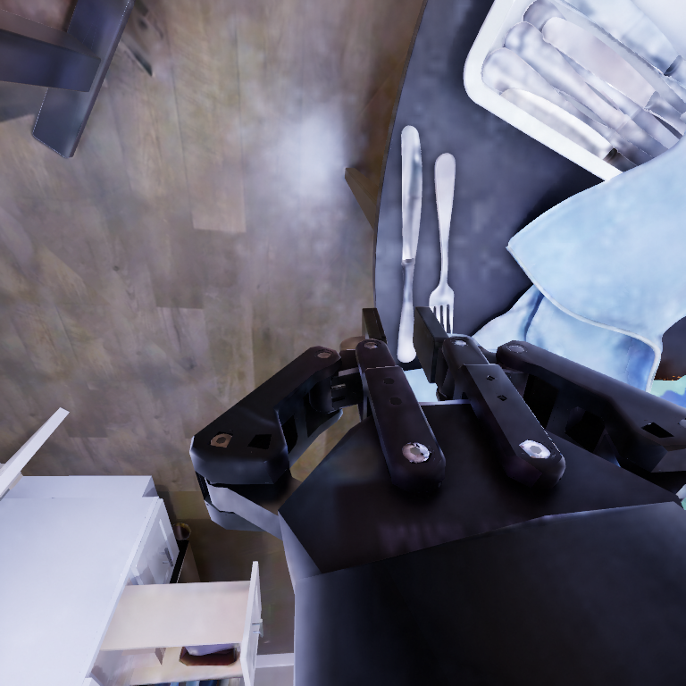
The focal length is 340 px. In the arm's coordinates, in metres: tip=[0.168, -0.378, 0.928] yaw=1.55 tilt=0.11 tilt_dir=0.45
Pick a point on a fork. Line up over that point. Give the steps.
Fork: at (440, 171)
Spot straight below the gripper: (327, 159)
Gap right in the picture ≈ 0.065 m
Gap up in the picture ≈ 0.051 m, ignoring height (the point only appears below the landing spot because of the viewpoint)
Picture right, in the arm's axes = (cos(yaw), sin(yaw)) = (cos(1.55), sin(1.55)) = (0.021, 1.000)
Picture up, in the arm's axes = (-sin(yaw), cos(yaw)) = (-1.000, 0.021)
Move = gap right × picture right + gap up × picture up = 0.065 × (0.021, 1.000) + 0.051 × (-1.000, 0.021) = (-0.050, 0.066) m
Target = tip + move = (0.168, -0.378) + (-0.050, 0.066) = (0.118, -0.312) m
Length of the move = √((-0.050)² + 0.066²) = 0.083 m
Lined up to begin with (within 0.02 m)? 0.083 ≥ 0.02, so no
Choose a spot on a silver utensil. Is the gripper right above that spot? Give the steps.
Silver utensil: at (529, 37)
Spot straight below the gripper: (327, 159)
Gap right in the picture ≈ 0.110 m
Gap up in the picture ≈ 0.129 m
Picture right, in the arm's axes = (cos(yaw), sin(yaw)) = (cos(1.55), sin(1.55)) = (0.021, 1.000)
Picture up, in the arm's axes = (-sin(yaw), cos(yaw)) = (-1.000, 0.021)
Move = gap right × picture right + gap up × picture up = 0.110 × (0.021, 1.000) + 0.129 × (-1.000, 0.021) = (-0.127, 0.113) m
Target = tip + move = (0.168, -0.378) + (-0.127, 0.113) = (0.041, -0.265) m
Length of the move = √((-0.127)² + 0.113²) = 0.170 m
Lined up (within 0.02 m)? 0.170 ≥ 0.02, so no
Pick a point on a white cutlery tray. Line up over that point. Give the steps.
White cutlery tray: at (487, 95)
Spot straight below the gripper: (327, 159)
Gap right in the picture ≈ 0.073 m
Gap up in the picture ≈ 0.098 m
Picture right, in the arm's axes = (cos(yaw), sin(yaw)) = (cos(1.55), sin(1.55)) = (0.021, 1.000)
Picture up, in the arm's axes = (-sin(yaw), cos(yaw)) = (-1.000, 0.021)
Move = gap right × picture right + gap up × picture up = 0.073 × (0.021, 1.000) + 0.098 × (-1.000, 0.021) = (-0.096, 0.075) m
Target = tip + move = (0.168, -0.378) + (-0.096, 0.075) = (0.072, -0.303) m
Length of the move = √((-0.096)² + 0.075²) = 0.122 m
Lined up to begin with (within 0.02 m)? 0.122 ≥ 0.02, so no
